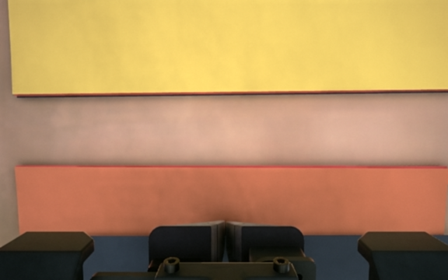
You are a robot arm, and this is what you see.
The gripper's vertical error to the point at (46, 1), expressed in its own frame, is 15.6 centimeters up.
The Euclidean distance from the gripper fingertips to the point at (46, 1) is 19.8 centimeters.
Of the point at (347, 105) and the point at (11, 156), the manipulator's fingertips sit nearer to the point at (347, 105).
